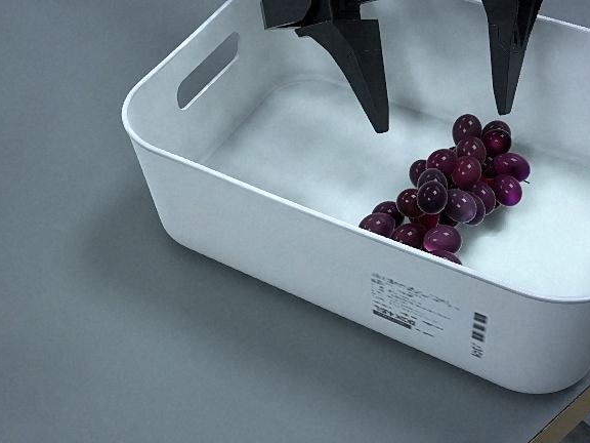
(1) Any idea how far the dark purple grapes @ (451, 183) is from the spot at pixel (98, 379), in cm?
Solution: ~23.0 centimeters.
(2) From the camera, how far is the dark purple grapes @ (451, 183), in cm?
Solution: ~52.0 centimeters.
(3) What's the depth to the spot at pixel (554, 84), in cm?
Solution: ~54.6 centimeters.
